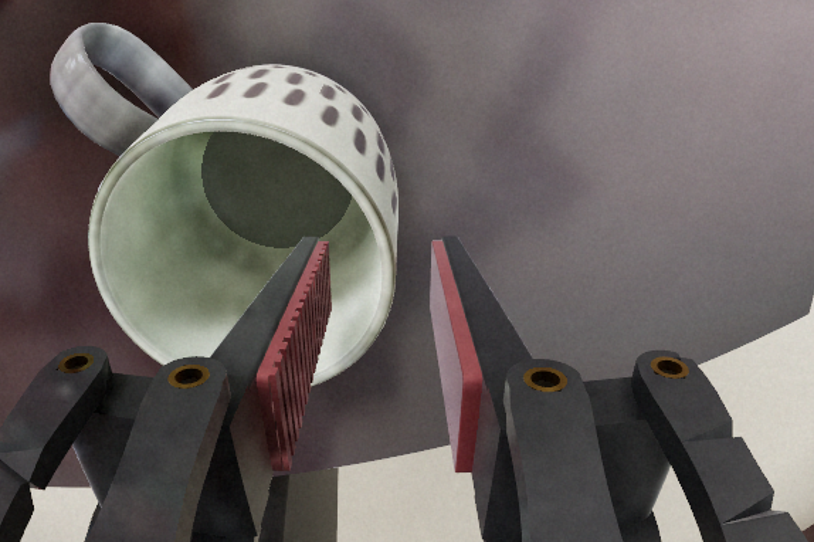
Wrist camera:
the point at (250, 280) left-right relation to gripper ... Left.
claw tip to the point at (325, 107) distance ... 5.5 centimeters.
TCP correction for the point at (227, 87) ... Left: 4.8 centimeters and up: 5.5 centimeters.
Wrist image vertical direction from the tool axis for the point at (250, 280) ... Down.
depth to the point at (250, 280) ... 21.8 centimeters.
